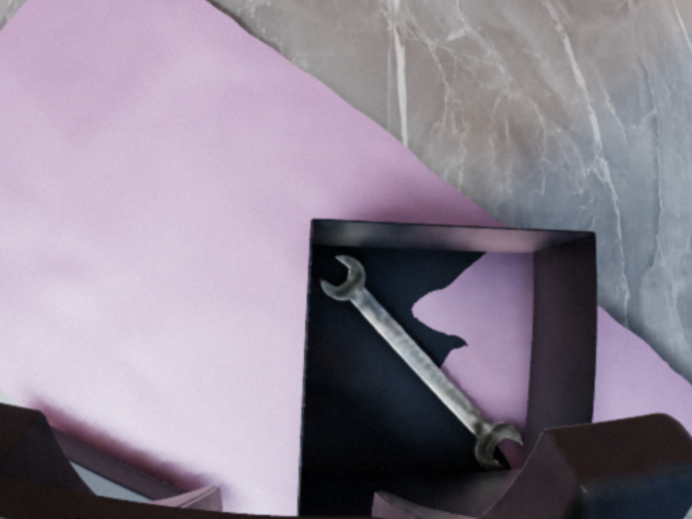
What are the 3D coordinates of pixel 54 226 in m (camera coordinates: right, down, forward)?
(-0.167, -0.016, 0.263)

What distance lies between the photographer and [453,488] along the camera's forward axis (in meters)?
0.239

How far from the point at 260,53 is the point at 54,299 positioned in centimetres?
18.6

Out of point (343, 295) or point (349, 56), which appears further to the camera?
point (349, 56)

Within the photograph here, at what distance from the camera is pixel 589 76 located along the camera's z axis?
301 millimetres

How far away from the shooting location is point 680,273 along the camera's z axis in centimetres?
29.2

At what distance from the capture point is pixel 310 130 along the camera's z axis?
280mm

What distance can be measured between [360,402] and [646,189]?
0.224m

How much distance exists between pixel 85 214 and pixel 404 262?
18.0 centimetres

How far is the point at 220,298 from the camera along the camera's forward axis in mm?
267

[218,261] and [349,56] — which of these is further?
[349,56]

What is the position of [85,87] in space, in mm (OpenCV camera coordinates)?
(-158, -103, 273)

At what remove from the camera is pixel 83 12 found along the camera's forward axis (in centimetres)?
27.7

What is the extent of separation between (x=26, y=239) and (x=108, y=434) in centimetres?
12.2

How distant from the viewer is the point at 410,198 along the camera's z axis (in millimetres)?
280

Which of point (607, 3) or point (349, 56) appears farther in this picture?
point (607, 3)

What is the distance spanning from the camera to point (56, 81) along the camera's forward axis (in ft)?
0.892
